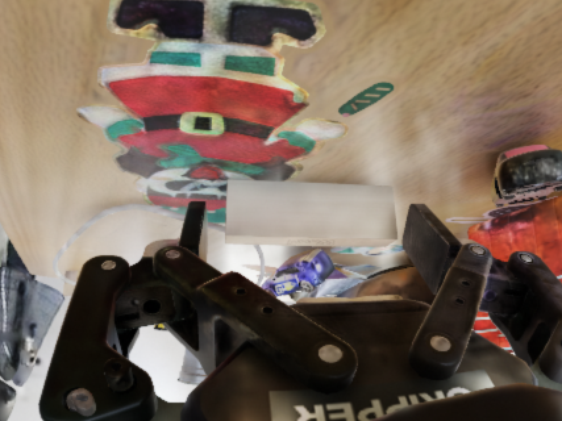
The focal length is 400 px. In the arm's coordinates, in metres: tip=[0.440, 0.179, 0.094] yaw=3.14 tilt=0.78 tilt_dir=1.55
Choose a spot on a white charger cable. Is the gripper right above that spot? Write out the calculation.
White charger cable: pixel (120, 208)
Going straight down, the gripper lands at: (304, 185)
Gap right in the image ≈ -0.092 m
Gap up in the image ≈ -0.032 m
Image right, in the arm's axes = (cos(yaw), sin(yaw)) = (cos(3.14), sin(3.14)) = (-1.000, 0.002)
Image up, in the arm's axes = (-sin(yaw), cos(yaw)) = (-0.002, -1.000)
Move = gap right * image right + gap up * image up = -0.092 * (-1.000, 0.002) + (-0.032) * (-0.002, -1.000) = (0.092, 0.032) m
Target = tip + move = (0.440, 0.179) + (0.092, 0.032) = (0.532, 0.211) m
Length of the move = sqrt(0.092^2 + 0.032^2) = 0.097 m
Lined up (within 0.02 m)? 0.097 >= 0.02, so no
